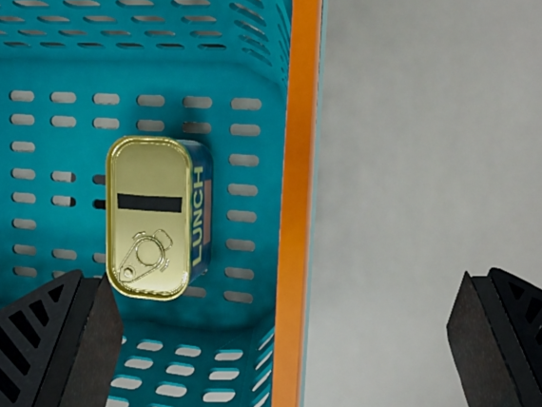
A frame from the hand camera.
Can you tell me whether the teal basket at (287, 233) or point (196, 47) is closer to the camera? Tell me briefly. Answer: The teal basket at (287, 233) is closer to the camera.
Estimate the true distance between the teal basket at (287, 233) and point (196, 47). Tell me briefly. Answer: roughly 18.5 cm
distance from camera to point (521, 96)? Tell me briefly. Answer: I'd estimate 28.9 cm.
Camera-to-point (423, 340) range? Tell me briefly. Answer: Maybe 31.9 cm.
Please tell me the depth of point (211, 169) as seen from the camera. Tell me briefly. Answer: That's 32.4 cm.
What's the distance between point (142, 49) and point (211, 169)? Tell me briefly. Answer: roughly 8.8 cm
